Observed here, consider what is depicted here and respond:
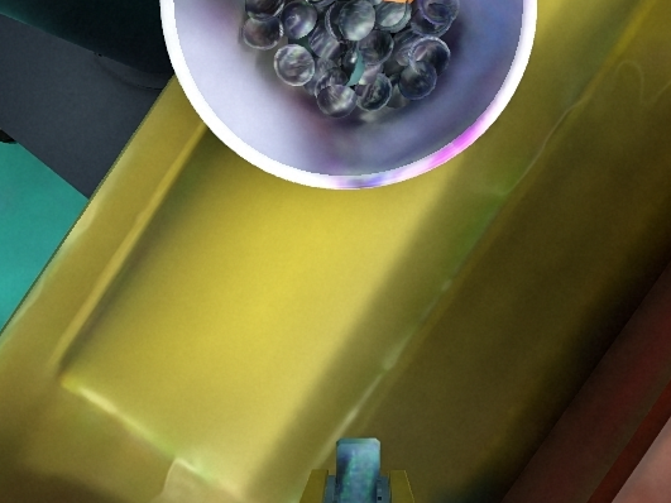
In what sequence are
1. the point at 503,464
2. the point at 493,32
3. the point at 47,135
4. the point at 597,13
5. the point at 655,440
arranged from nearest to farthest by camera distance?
the point at 655,440, the point at 493,32, the point at 597,13, the point at 503,464, the point at 47,135

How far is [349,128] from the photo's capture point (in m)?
0.229

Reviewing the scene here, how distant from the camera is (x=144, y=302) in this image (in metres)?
0.262

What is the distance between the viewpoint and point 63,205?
3.381 ft

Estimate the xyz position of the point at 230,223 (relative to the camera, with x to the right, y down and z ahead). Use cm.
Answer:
(-4.5, -1.2, 25.4)

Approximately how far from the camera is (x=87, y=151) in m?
0.733

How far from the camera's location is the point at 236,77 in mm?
219

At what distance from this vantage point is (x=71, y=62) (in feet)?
2.360

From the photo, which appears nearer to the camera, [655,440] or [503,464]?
[655,440]

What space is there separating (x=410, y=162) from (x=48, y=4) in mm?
349

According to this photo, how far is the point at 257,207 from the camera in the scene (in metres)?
0.253

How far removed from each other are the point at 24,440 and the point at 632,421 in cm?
25.3

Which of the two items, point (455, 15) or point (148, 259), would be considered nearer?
point (455, 15)

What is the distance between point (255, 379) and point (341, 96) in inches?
5.02

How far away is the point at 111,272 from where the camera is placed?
261 millimetres

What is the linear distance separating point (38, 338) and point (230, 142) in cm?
13.5

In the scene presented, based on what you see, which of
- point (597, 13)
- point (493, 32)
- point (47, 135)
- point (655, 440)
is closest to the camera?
point (655, 440)

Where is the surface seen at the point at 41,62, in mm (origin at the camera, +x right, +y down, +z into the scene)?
(-357, -230, 722)

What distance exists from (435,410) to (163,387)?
11.9 centimetres

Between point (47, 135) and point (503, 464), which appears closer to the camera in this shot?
point (503, 464)

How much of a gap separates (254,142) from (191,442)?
0.141 meters

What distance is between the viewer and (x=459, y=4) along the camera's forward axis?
0.215 m

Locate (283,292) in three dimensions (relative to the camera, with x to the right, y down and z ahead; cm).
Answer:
(-2.2, 1.7, 25.7)
